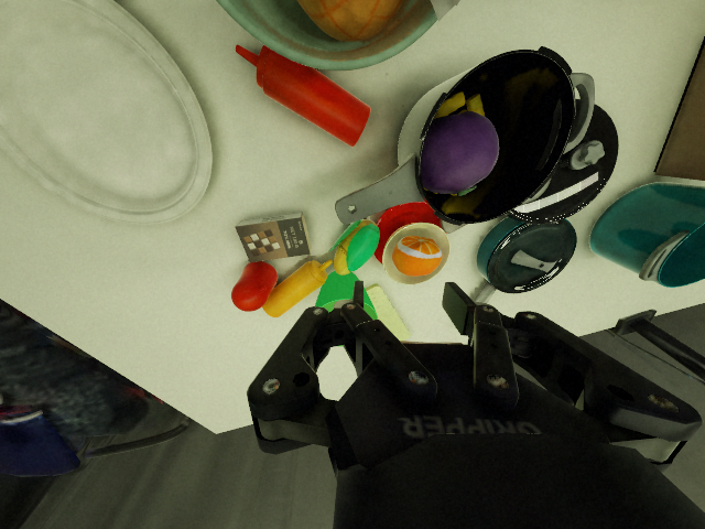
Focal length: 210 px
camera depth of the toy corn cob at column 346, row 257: 0.242 metres
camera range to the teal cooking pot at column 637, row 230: 0.251 metres
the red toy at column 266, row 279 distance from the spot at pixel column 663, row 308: 0.728 metres
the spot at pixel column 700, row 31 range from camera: 0.200 metres
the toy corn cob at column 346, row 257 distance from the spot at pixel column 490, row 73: 0.200 metres
